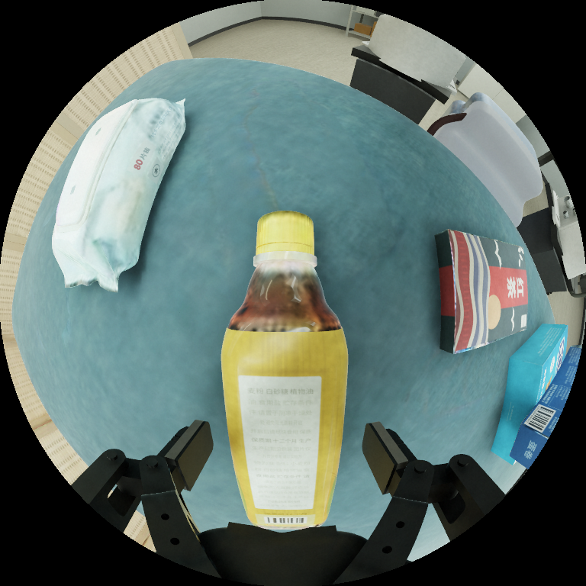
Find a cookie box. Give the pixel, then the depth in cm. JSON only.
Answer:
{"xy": [513, 358], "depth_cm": 12.5}

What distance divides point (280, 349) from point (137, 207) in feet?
0.47

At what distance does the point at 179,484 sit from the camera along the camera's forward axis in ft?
0.16

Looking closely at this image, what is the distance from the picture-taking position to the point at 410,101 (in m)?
0.18

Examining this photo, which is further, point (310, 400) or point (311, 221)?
point (311, 221)

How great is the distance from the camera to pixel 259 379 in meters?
0.07

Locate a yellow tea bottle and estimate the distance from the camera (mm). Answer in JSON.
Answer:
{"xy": [272, 414], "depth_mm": 74}

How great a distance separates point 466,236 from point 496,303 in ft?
0.22

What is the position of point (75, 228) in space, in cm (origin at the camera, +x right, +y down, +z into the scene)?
(-15.1, -4.5, 7.7)

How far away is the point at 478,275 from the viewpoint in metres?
0.12

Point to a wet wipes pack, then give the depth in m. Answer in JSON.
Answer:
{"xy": [115, 150], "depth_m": 0.079}

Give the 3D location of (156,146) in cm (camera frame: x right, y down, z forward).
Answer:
(-10.9, -11.7, 10.5)

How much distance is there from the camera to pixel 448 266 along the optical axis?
122mm

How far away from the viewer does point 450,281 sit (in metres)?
0.12

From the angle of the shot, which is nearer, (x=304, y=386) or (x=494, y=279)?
(x=304, y=386)

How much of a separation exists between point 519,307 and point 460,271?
11.4 cm

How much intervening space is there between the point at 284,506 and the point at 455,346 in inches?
6.24

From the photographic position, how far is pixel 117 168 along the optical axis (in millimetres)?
85

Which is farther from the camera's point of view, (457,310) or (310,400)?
(457,310)

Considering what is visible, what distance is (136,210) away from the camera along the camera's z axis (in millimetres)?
110
